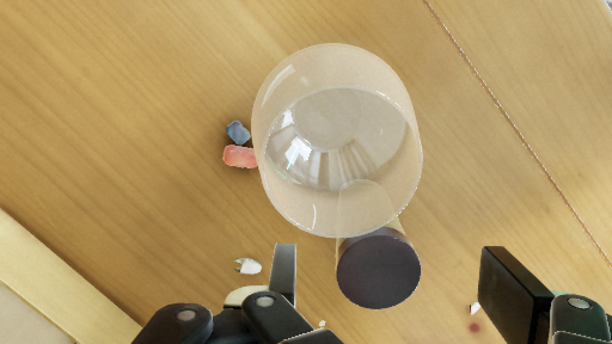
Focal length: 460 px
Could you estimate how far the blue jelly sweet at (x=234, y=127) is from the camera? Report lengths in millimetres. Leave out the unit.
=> 292
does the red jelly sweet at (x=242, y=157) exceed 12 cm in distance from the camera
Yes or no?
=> yes
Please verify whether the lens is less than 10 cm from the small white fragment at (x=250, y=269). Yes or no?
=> no
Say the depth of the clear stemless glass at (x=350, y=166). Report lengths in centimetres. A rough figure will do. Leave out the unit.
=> 29
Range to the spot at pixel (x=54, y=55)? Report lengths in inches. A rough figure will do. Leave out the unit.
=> 11
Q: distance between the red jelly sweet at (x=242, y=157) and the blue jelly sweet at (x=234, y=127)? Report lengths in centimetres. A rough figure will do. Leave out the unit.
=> 2
